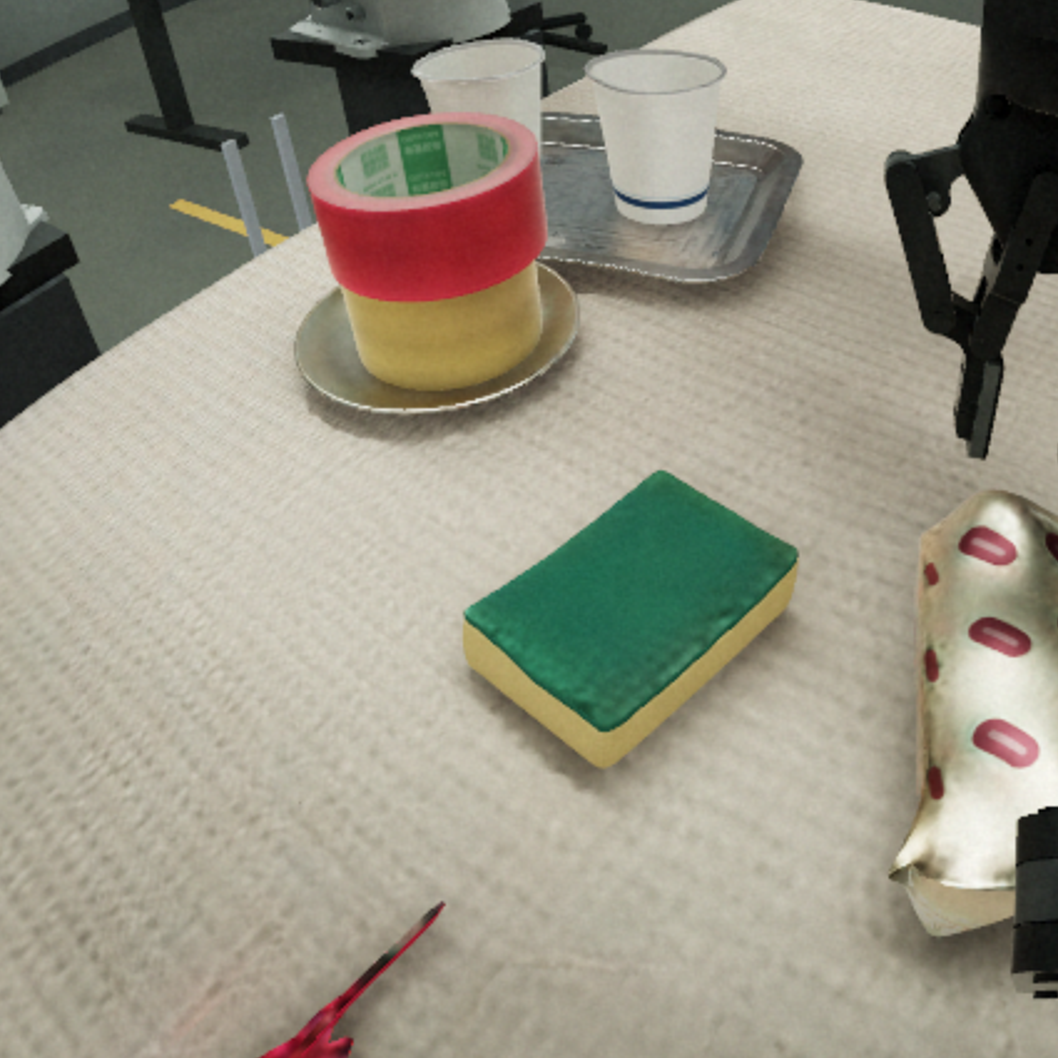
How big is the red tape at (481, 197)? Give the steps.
Real size: about 9.6 cm
Edges: (318, 226), (542, 189)
Size in the image = sqrt((542 - 318)^2 + (226 - 189)^2) = 227 px
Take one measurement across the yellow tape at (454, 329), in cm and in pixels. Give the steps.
Real size: about 8.8 cm
Edges: (356, 343), (542, 319)
Size in the image = sqrt((542 - 356)^2 + (343 - 319)^2) = 188 px
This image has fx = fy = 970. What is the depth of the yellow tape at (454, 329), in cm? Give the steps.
Distance = focal length * real size / size in the image = 970 * 8.8 / 188 = 45.4 cm
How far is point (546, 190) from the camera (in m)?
0.57
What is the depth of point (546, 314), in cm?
46.6
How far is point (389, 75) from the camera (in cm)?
77.9
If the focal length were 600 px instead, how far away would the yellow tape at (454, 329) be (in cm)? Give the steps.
Distance = focal length * real size / size in the image = 600 * 8.8 / 188 = 28.1 cm
